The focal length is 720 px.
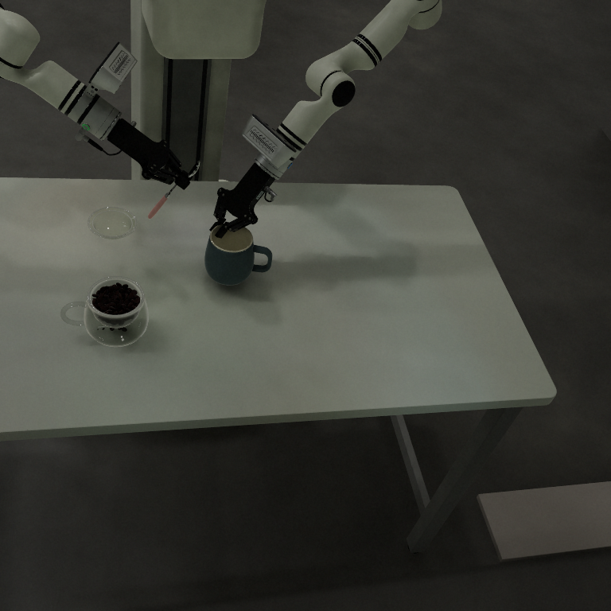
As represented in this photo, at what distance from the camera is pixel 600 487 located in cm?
206.3

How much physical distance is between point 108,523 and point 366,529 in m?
0.651

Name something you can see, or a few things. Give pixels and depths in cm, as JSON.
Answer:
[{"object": "dark blue cup", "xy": [239, 259], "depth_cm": 128.1}, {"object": "clear glass saucer", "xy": [116, 218], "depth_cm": 141.4}]

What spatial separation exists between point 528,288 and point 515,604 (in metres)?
1.181

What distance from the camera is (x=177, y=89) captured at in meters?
1.601

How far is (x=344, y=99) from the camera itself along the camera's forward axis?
122.3cm

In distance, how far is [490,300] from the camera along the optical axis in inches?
56.92

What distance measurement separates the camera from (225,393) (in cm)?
118.6

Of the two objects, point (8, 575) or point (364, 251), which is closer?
point (364, 251)

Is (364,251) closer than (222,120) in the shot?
Yes

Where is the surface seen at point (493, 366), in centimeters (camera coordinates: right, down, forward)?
(34.7, 11.2, 132.7)

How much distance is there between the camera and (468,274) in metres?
1.486

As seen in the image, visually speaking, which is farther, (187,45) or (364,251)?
(364,251)

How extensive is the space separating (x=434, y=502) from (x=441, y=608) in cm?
29.6

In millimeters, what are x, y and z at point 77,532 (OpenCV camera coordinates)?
(-550, 548, 1738)

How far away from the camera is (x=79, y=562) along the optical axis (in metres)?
1.691

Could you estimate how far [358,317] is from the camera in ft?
4.439

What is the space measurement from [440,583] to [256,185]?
3.725 feet
